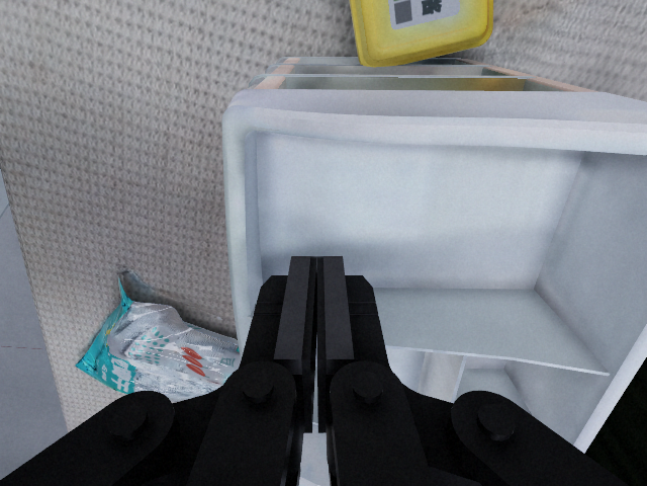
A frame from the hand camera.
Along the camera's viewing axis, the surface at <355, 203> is 0.163 m out.
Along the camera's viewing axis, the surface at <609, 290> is 0.140 m out.
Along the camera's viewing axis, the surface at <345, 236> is 0.171 m out.
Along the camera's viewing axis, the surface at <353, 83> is 0.195 m out.
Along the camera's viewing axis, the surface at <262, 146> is 0.150 m out.
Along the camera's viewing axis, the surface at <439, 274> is 0.182 m out.
